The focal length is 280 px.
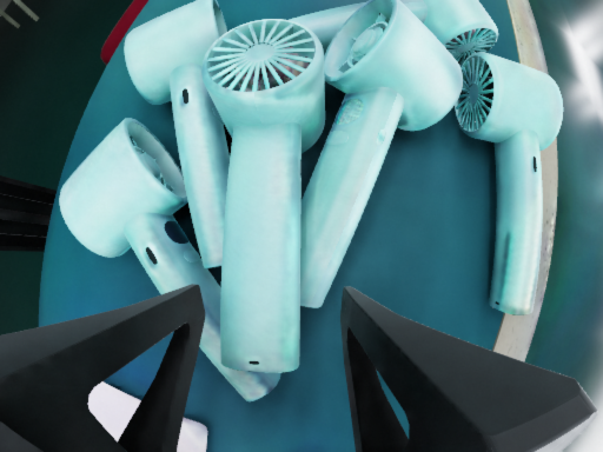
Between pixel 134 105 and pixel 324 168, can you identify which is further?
pixel 134 105

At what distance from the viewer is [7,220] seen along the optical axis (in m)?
0.234

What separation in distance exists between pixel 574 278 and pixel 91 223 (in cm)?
31.5

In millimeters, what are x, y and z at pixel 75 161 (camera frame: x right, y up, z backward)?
(-165, 47, -156)

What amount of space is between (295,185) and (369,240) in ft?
0.199

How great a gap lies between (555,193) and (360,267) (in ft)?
0.534

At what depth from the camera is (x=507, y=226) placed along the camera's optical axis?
0.126m

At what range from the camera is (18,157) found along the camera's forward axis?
910 mm

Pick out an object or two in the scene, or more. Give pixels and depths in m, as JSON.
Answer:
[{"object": "handheld fan", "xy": [264, 228], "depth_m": 0.102}]

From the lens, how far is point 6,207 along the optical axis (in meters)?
0.231

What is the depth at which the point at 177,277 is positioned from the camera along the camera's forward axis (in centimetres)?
11.2

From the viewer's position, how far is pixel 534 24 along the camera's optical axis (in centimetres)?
16.0

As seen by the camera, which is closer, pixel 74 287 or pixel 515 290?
pixel 515 290

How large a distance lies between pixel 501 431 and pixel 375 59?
11.4 cm

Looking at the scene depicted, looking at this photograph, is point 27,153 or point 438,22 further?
point 27,153

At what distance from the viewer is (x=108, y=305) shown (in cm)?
14.7

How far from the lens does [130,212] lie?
0.354 ft

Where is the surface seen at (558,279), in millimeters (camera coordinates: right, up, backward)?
(192, -40, -144)
